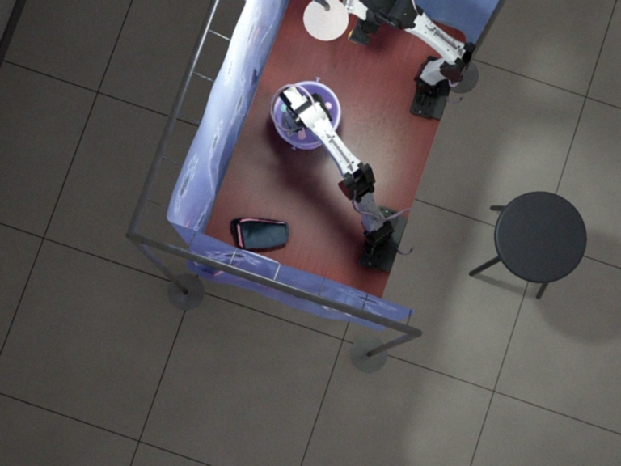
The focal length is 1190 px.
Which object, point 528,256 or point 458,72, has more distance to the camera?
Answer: point 528,256
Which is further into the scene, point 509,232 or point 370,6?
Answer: point 509,232
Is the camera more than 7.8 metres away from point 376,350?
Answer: No
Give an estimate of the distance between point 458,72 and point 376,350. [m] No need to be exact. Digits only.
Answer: 1.1
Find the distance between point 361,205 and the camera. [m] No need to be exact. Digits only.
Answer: 3.5
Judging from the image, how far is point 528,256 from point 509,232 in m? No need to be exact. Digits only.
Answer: 0.1
